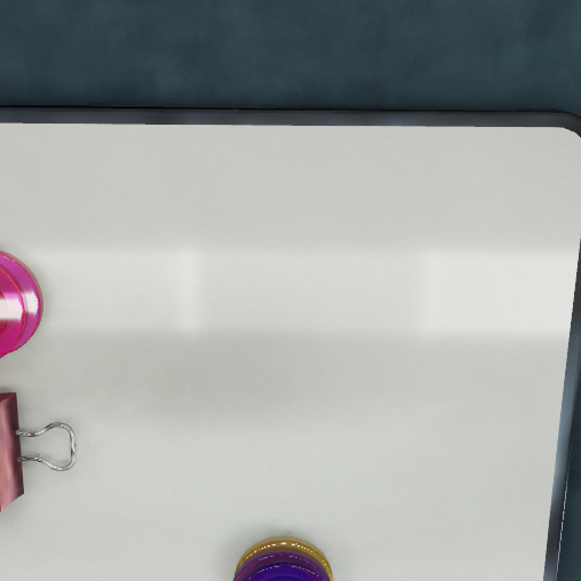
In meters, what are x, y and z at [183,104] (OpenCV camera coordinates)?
(-0.029, -0.051, 0.235)

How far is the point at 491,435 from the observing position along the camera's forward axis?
0.250 meters

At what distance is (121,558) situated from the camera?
256mm

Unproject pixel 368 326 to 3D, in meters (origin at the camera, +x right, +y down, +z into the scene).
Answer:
(0.022, 0.011, 0.243)

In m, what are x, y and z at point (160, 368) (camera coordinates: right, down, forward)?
(-0.038, 0.023, 0.244)

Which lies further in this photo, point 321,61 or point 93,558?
point 93,558

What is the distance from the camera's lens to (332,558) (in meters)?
0.257

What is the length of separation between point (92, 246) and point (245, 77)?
0.063 metres

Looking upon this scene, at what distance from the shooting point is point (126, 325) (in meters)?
0.241

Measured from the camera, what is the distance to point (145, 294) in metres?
0.239

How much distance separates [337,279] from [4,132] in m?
0.100

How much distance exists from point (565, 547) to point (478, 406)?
0.191ft

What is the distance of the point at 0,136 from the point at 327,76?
90 millimetres

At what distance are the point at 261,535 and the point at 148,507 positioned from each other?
1.40 inches

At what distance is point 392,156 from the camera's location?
23.3 centimetres

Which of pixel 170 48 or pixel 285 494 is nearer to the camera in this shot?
pixel 170 48

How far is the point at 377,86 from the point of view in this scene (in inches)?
9.26

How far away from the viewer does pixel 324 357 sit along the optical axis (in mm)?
244

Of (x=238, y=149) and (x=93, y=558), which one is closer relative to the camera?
(x=238, y=149)

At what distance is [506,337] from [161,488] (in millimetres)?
111

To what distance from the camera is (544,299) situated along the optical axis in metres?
0.242
